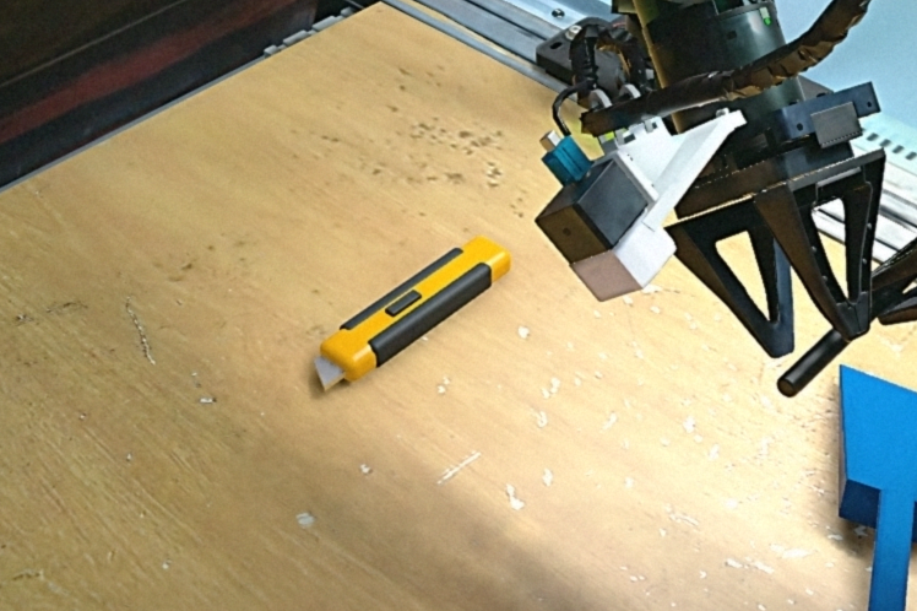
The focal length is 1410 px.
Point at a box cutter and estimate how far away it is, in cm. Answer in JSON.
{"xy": [381, 322], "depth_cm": 83.4}
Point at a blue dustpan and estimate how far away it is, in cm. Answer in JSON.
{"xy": [889, 463], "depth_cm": 78.8}
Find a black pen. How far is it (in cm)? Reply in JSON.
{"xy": [819, 353], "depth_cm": 61.9}
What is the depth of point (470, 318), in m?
0.864
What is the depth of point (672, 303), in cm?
88.1
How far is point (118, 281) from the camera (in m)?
0.871
